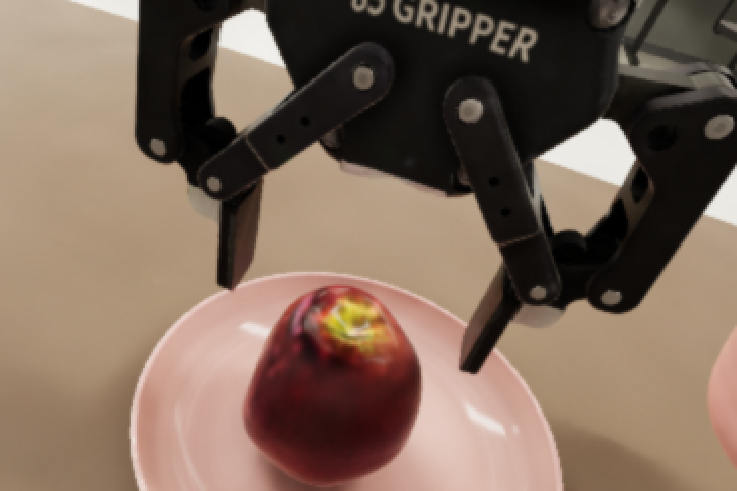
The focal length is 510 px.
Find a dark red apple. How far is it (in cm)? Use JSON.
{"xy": [341, 367], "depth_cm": 18.3}
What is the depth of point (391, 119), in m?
0.127
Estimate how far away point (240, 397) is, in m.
0.259
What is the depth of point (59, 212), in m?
0.344
